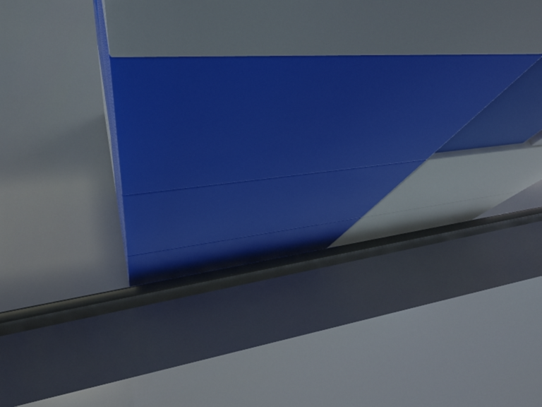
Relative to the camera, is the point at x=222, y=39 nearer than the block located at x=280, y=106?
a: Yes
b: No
a
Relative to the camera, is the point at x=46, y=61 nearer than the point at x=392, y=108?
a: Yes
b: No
b
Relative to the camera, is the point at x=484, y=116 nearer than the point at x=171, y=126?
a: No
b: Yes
a
